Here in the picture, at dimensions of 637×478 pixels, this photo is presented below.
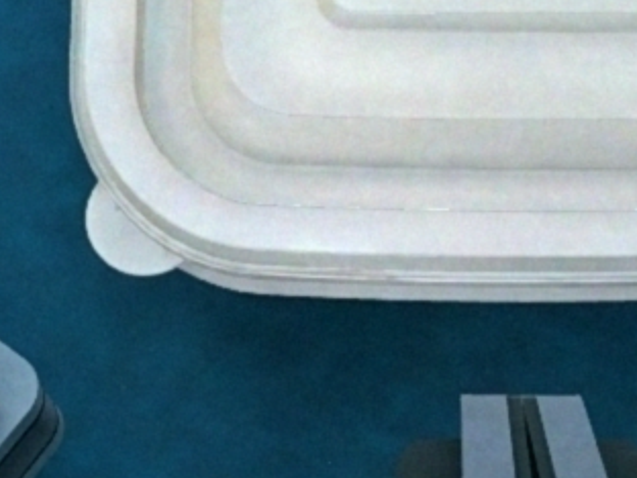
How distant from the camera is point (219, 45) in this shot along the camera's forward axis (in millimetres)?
201

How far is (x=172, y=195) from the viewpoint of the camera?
197mm

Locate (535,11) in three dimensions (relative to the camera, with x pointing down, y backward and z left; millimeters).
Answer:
(-32, -197, -31)

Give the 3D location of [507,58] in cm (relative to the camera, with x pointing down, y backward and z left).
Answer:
(-2.6, -19.8, -2.7)

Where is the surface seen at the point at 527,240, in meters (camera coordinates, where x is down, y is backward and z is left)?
(0.000, -0.192, -0.029)

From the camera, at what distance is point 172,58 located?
0.207 m

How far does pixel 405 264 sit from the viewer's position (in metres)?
0.195

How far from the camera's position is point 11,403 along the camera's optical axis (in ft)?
0.607

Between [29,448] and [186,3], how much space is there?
2.69 inches

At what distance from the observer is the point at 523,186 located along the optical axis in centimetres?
19.9

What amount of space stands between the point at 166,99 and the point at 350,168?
0.094 feet

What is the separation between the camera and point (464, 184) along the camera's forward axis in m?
0.200

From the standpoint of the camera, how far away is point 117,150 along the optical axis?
0.199 meters

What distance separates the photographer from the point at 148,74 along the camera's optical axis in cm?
20.6
